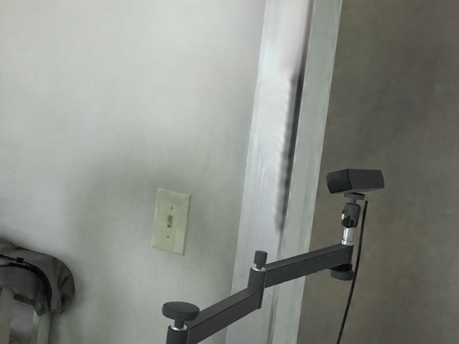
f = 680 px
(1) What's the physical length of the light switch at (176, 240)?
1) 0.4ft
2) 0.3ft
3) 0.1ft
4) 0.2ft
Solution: 1)
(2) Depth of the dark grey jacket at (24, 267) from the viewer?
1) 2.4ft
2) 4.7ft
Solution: 2)
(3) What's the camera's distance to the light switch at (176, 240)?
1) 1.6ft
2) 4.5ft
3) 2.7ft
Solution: 2)
